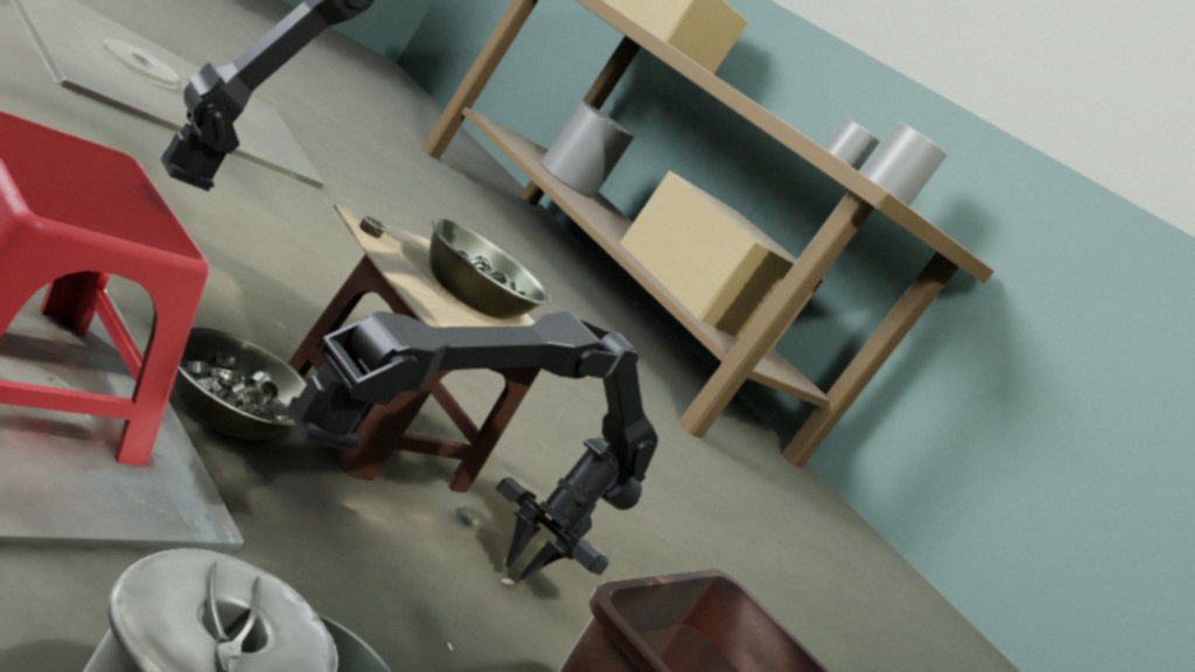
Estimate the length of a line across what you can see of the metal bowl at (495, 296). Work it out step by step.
Real size ≈ 17.8 cm
Edge pixels: (430, 241), (533, 310)
Size in pixels = √((533 − 430)² + (310 − 241)²) = 124 px
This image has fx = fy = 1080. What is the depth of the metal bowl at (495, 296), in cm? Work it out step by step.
Distance = focal length × real size / size in pixels = 1080 × 17.8 / 124 = 155.0 cm
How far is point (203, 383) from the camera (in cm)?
139.3
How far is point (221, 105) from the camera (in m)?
1.512
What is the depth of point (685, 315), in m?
2.867
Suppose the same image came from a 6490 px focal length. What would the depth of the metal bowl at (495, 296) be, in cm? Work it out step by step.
Distance = focal length × real size / size in pixels = 6490 × 17.8 / 124 = 931.6 cm
